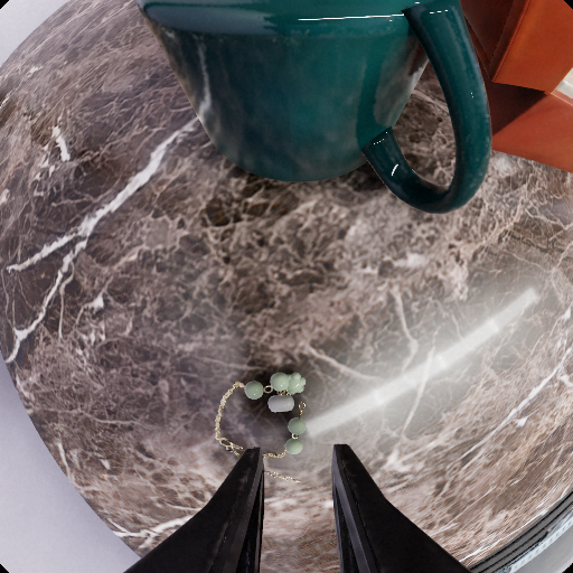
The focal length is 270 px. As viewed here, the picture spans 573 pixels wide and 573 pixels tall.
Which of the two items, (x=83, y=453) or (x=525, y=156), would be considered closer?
(x=525, y=156)

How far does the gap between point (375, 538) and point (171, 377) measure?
107mm

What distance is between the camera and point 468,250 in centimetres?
10.7

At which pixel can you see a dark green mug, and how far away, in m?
[307,84], 0.047 m

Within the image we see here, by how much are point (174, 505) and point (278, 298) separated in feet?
0.477

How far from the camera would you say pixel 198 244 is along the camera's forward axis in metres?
0.113

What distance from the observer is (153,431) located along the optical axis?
0.388ft

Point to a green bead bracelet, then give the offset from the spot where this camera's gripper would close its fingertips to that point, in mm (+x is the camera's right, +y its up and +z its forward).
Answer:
(281, 379), offset (-6, 25, 19)

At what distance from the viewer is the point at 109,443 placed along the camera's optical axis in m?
0.120

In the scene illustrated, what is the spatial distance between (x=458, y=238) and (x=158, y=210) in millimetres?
138

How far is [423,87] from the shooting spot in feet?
0.341

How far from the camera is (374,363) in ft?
0.366

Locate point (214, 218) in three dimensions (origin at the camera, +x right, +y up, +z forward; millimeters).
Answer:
(-31, 29, 112)

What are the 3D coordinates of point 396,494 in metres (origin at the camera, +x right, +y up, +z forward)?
(0.062, -0.116, 0.114)

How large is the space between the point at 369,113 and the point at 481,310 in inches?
4.05

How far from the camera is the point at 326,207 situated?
110 mm

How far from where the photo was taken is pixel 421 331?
0.110 m
